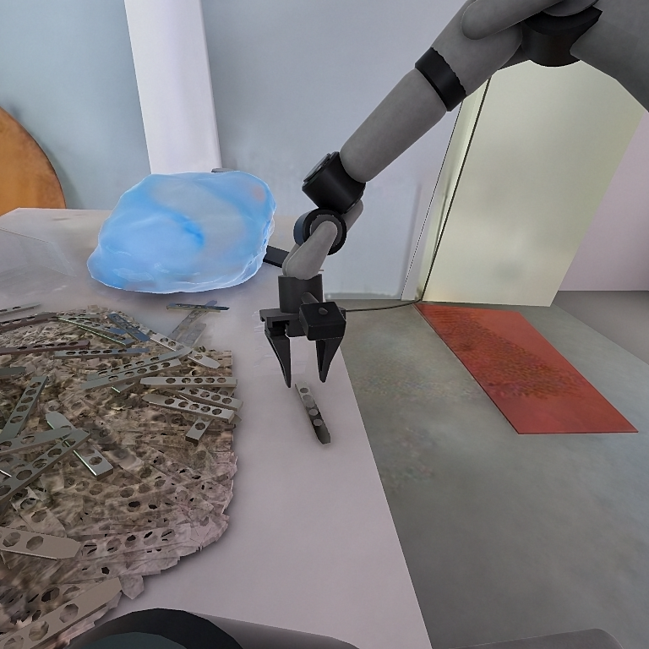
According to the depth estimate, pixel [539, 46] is 0.375 meters from the camera.
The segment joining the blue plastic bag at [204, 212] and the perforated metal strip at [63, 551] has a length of 0.607 meters.
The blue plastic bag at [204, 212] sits 0.771 meters from the camera.
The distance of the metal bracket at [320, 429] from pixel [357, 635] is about 0.212 meters.
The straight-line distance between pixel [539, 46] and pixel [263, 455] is 0.511 meters.
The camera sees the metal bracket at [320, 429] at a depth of 0.483 meters.
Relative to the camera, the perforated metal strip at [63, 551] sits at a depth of 0.327 meters.
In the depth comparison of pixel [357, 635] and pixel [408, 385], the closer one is pixel [357, 635].
